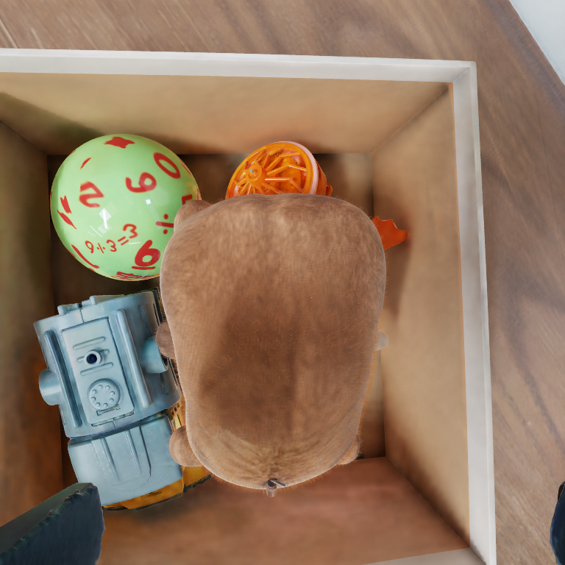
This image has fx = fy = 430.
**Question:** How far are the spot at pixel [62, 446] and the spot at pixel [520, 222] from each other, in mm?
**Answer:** 293

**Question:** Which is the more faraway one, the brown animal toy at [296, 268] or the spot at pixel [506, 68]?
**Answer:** spot at pixel [506, 68]

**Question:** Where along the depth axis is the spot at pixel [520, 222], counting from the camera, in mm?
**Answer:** 267

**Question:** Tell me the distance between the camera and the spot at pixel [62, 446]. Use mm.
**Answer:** 226

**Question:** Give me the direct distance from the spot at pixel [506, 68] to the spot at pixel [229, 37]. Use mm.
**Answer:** 169

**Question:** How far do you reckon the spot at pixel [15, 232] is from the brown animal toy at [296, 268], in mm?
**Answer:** 139

